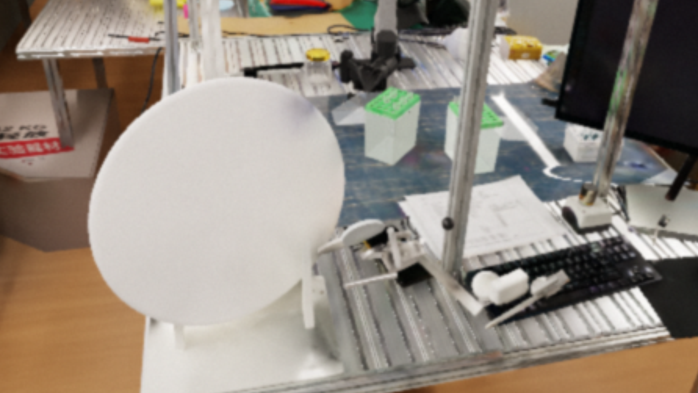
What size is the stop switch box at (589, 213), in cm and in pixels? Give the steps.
Actual size ≈ 9.4 cm
Opposite edges: (574, 195), (604, 231)
Size in pixels = √((604 - 574)² + (231 - 195)²) = 47 px
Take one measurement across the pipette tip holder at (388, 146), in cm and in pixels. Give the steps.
Actual size ≈ 20.0 cm
Opposite edges: (333, 118), (415, 129)
Size in pixels = √((415 - 333)² + (129 - 118)²) = 83 px
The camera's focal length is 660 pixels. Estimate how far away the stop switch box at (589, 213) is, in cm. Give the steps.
Depth = focal length · actual size / size in pixels = 660 · 9.4 / 47 = 132.0 cm
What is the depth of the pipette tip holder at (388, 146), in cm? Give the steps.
Depth = focal length · actual size / size in pixels = 660 · 20.0 / 83 = 159.0 cm
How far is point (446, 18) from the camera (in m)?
2.53
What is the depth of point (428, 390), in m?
1.91
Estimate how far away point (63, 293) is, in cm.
216.3
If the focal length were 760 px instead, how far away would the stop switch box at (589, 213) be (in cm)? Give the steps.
Depth = focal length · actual size / size in pixels = 760 · 9.4 / 47 = 152.0 cm
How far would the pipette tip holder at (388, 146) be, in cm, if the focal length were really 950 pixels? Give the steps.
Depth = focal length · actual size / size in pixels = 950 · 20.0 / 83 = 228.9 cm
